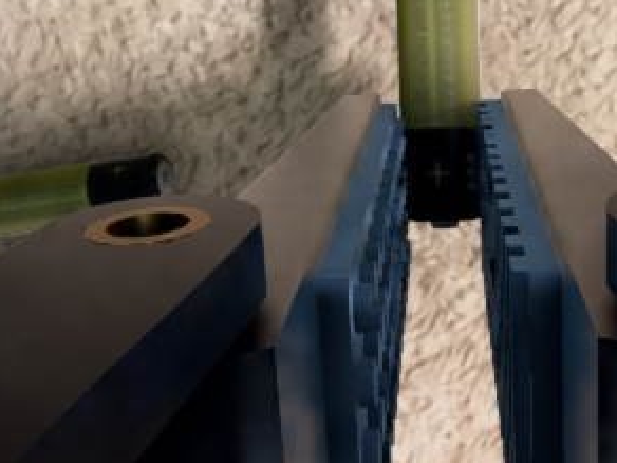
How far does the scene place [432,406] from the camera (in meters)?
0.165

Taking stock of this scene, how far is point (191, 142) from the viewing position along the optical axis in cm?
16.4

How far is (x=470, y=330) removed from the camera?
0.160 m

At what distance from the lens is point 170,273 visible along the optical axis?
40 mm

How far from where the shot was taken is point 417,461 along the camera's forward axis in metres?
0.167

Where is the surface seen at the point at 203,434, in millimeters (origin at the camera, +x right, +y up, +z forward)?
(-5, -9, 44)

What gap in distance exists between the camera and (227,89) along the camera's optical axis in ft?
0.526

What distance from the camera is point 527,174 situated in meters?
0.075

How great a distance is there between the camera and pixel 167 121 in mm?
164

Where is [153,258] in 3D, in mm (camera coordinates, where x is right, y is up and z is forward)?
(-7, -1, 42)

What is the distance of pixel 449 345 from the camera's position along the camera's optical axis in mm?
161

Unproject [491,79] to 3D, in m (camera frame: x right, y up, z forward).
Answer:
(0.031, 0.026, 0.150)
